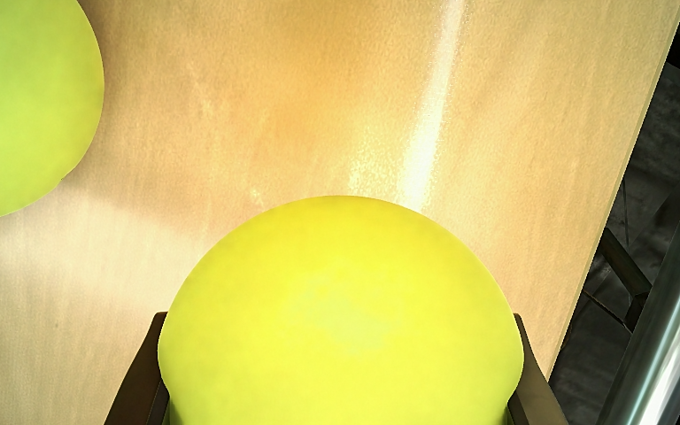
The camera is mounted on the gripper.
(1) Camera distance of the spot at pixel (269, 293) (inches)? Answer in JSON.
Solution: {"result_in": 3.6}
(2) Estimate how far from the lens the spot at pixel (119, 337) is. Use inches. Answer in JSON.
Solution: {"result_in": 8.2}
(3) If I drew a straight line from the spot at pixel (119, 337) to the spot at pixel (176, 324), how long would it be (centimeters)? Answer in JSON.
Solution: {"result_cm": 11.8}
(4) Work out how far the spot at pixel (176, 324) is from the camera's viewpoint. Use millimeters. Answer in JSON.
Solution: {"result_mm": 101}
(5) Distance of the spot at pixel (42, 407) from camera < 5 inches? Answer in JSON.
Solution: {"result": false}
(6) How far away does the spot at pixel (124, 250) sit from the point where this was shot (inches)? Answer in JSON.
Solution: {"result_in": 7.7}
